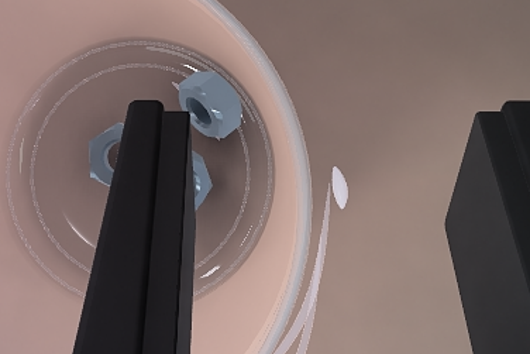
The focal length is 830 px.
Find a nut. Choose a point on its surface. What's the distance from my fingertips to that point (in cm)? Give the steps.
Where the fingertips would meet: pixel (325, 169), depth ~ 10.5 cm
Nut: pixel (200, 98), depth ~ 23.4 cm
Forward = object depth - fingertip depth = 23.4 - 10.5 = 12.9 cm
Right of the fingertips ~ -2.1 cm
Down from the fingertips ~ -0.6 cm
Distance = sqrt(forward**2 + right**2 + down**2) = sqrt(12.9**2 + (-2.1)**2 + (-0.6)**2) = 13.1 cm
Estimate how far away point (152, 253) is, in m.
0.082
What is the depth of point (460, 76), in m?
0.256
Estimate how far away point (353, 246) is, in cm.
25.2
